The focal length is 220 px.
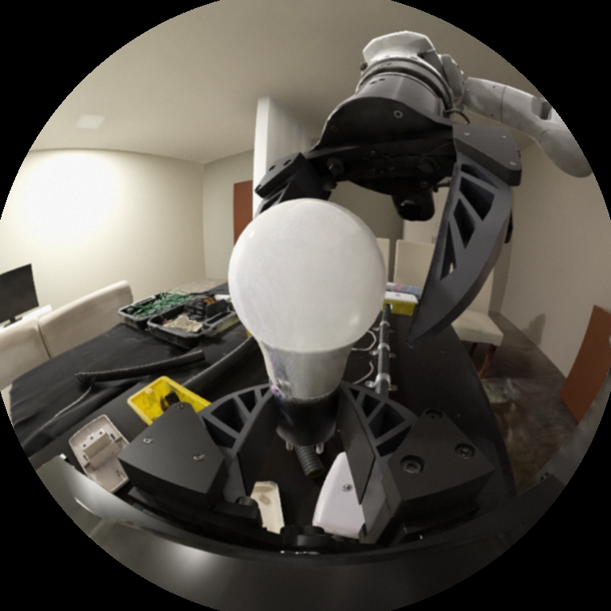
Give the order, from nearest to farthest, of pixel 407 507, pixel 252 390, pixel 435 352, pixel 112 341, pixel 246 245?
pixel 407 507 → pixel 246 245 → pixel 252 390 → pixel 435 352 → pixel 112 341

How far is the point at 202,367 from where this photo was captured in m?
0.352

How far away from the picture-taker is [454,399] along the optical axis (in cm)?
26.2

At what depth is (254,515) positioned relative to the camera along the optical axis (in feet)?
0.093

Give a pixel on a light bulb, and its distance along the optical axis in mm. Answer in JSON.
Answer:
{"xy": [332, 267], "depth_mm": 54}

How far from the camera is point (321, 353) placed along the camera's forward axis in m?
0.068

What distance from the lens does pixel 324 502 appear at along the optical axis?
0.371 feet

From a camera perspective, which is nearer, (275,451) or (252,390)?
(252,390)

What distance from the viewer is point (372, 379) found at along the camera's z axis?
0.331m

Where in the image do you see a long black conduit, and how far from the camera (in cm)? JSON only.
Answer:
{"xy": [101, 375], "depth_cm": 26.4}

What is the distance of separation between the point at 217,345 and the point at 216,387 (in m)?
0.139

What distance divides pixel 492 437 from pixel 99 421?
0.537 meters

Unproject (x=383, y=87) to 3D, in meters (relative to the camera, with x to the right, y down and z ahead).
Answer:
(0.043, -0.118, 0.071)

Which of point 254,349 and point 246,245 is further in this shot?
point 254,349

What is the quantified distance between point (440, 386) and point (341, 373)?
0.316 metres

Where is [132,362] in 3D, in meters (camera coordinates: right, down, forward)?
(-0.382, 0.126, 0.365)

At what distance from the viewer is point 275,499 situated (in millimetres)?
146

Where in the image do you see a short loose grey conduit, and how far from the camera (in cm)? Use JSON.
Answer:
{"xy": [305, 453], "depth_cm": 18.6}

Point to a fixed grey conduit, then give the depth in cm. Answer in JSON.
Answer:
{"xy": [386, 386], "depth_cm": 28.6}

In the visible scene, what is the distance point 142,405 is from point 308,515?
23.9 centimetres

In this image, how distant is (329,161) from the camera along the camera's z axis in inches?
4.35
